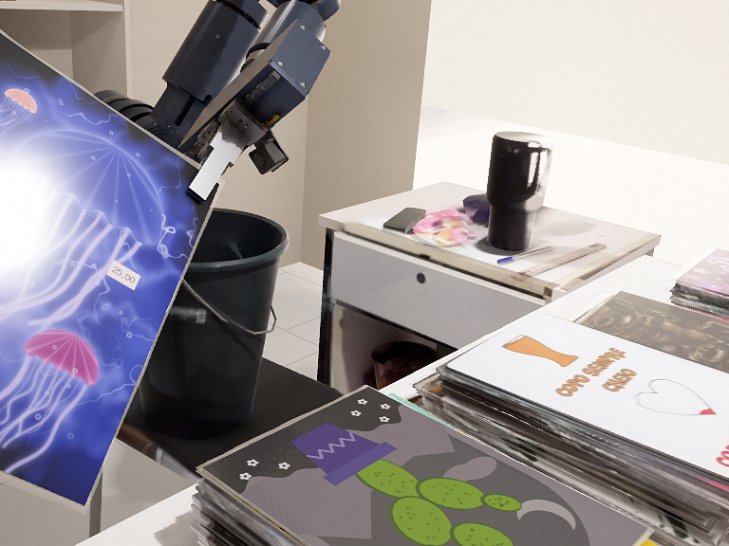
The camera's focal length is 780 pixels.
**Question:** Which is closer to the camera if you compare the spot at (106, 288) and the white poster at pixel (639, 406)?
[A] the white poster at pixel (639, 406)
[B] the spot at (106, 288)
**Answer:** [B]

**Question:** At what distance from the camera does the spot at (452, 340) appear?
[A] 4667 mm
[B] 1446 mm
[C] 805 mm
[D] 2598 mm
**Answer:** [B]

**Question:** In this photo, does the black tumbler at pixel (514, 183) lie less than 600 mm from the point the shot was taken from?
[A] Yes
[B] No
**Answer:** [B]

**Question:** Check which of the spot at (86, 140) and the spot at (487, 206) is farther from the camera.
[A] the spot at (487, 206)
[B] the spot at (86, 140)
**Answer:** [A]

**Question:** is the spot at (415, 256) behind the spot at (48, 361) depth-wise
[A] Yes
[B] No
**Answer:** [A]

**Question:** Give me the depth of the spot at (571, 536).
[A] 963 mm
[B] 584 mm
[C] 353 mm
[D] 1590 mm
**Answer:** [B]

